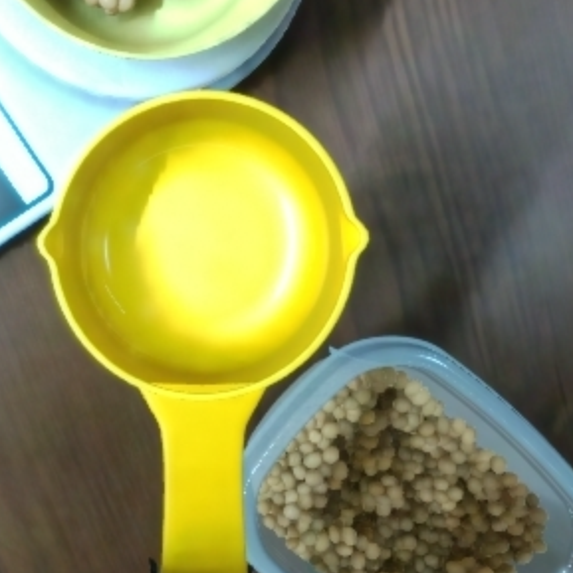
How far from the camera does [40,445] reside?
1.085ft

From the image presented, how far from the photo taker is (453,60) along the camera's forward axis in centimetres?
36.4

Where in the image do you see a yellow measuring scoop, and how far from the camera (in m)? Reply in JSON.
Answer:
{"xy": [242, 246], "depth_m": 0.180}

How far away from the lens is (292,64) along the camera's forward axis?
344mm

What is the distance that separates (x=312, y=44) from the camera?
34.6cm

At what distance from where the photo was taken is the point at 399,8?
355 millimetres

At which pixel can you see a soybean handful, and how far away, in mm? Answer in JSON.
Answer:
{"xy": [371, 381], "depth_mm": 307}

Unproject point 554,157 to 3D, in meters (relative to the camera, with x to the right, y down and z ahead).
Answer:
(0.126, -0.060, 0.383)

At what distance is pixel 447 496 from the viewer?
33.9cm

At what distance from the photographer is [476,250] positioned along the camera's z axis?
1.242ft

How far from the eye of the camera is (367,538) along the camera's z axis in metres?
0.330
